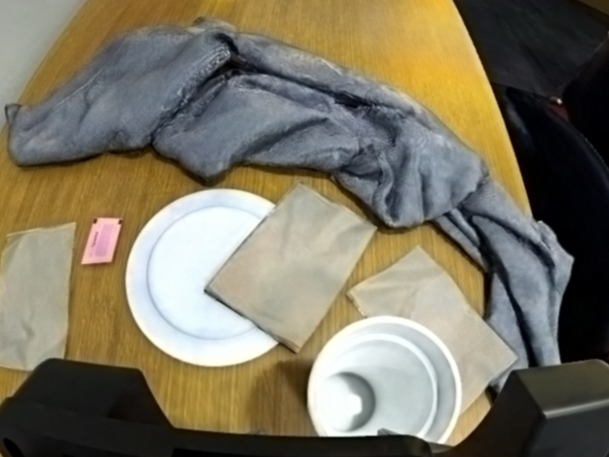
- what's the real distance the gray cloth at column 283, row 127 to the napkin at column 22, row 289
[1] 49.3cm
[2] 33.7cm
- 2
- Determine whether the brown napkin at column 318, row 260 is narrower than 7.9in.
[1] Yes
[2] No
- 1
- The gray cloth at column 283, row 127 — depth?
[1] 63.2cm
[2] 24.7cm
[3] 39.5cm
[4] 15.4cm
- 3
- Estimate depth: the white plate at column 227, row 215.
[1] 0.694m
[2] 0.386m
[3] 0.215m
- 2
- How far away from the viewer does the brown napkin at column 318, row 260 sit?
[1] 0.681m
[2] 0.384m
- 2
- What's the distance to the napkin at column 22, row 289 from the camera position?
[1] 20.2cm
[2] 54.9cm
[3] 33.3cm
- 3
